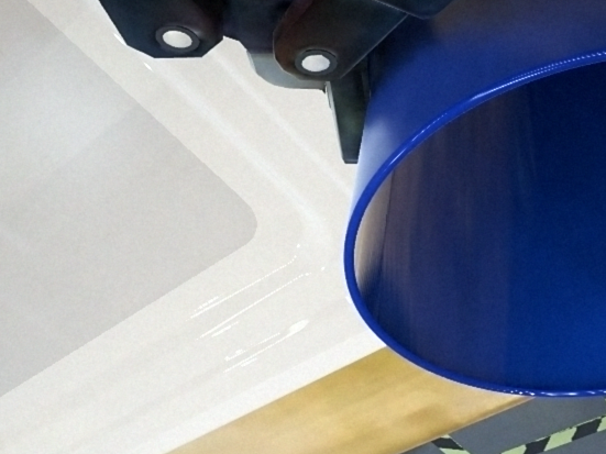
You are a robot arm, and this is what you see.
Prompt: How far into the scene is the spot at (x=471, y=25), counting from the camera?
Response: It's about 10.5 cm away.

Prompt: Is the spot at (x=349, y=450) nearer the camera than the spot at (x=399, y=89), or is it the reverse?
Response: The closer one is the spot at (x=399, y=89).

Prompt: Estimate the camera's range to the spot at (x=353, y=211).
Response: Around 11.1 cm.

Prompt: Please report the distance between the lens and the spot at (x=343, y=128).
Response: Depth: 14.1 cm.

